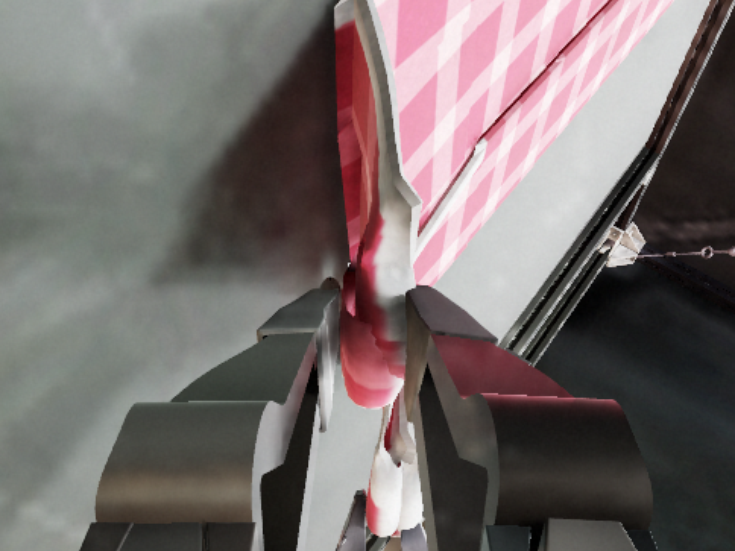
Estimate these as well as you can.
<question>does the camera sit more than 9 centimetres from the point at 301,169
(yes/no)</question>
<answer>yes</answer>
<question>What is the depth value of the point at 131,421, in cm?</question>
<answer>Roughly 9.3 centimetres.</answer>
<question>checking depth order, the point at 488,229 or the point at 37,245 nearer the camera?</question>
<answer>The point at 37,245 sits closer.</answer>
<question>For this photo, is the point at 702,369 or the point at 167,468 closer to the camera?</question>
<answer>The point at 167,468 is in front.</answer>
<question>What's the depth of the point at 723,132 in this frame, in cm?</question>
<answer>Depth: 79.4 centimetres.</answer>
